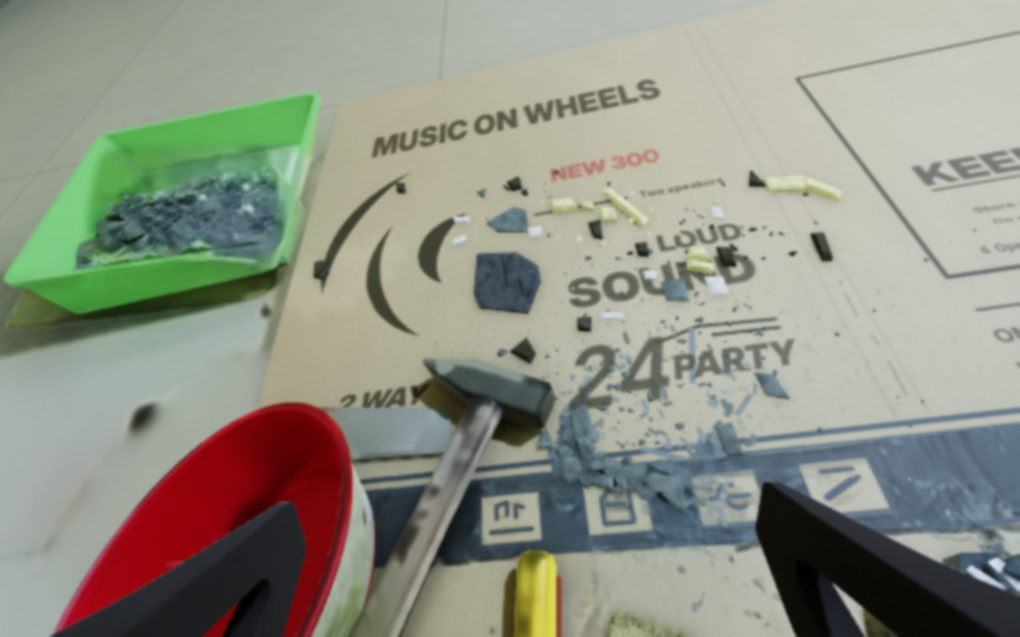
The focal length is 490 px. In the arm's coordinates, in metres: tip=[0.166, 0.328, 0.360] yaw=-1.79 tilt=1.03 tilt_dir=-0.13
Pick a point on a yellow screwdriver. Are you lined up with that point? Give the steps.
Yellow screwdriver: at (533, 610)
Where the gripper would land if lowered straight down: (597, 617)
Offset right in the picture ≈ -0.040 m
Offset up in the picture ≈ 0.003 m
Picture right, in the arm's axes = (cos(yaw), sin(yaw)) = (cos(-1.79), sin(-1.79)) = (-0.217, -0.976)
Picture up, in the arm's axes = (-sin(yaw), cos(yaw)) = (0.976, -0.217)
Move = offset right · picture right + offset up · picture up = -0.040 · (-0.217, -0.976) + 0.003 · (0.976, -0.217) = (0.012, 0.038) m
New position = tip + move = (0.166, 0.328) + (0.012, 0.038) = (0.178, 0.366) m
Distance to move = √(0.012² + 0.038²) = 0.040 m
Lined up (within 0.02 m)? 0.040 ≥ 0.02, so no
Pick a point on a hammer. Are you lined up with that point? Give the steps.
Hammer: at (404, 569)
Where the gripper would land if lowered straight down: (597, 617)
Offset right in the picture ≈ -0.129 m
Offset up in the picture ≈ 0.031 m
Picture right, in the arm's axes = (cos(yaw), sin(yaw)) = (cos(-1.79), sin(-1.79)) = (-0.217, -0.976)
Picture up, in the arm's axes = (-sin(yaw), cos(yaw)) = (0.976, -0.217)
Move = offset right · picture right + offset up · picture up = -0.129 · (-0.217, -0.976) + 0.031 · (0.976, -0.217) = (0.058, 0.119) m
New position = tip + move = (0.166, 0.328) + (0.058, 0.119) = (0.224, 0.447) m
Distance to move = √(0.058² + 0.119²) = 0.132 m
Lined up (within 0.02 m)? 0.132 ≥ 0.02, so no
